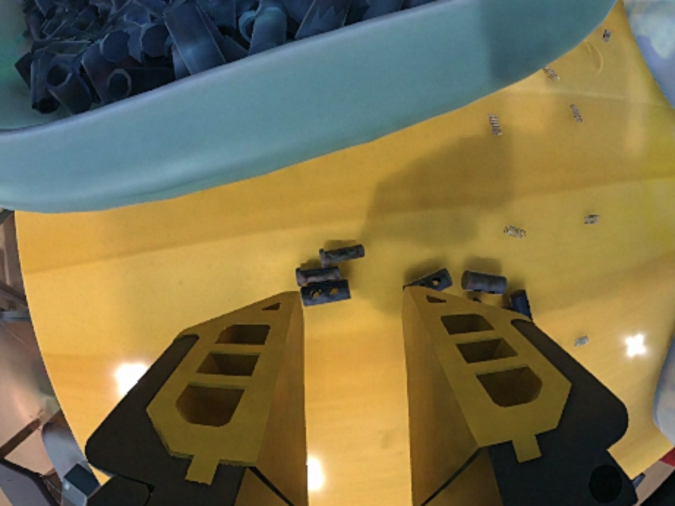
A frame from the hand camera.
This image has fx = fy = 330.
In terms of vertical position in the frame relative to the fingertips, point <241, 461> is further down.
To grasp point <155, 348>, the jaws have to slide left.
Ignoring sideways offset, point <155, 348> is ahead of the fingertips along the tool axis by 9 mm.
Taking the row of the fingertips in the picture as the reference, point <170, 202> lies above it.
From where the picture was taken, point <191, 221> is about 125 mm away.
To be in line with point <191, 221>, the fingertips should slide 65 mm left.
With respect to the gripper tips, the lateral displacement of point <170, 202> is 74 mm left.
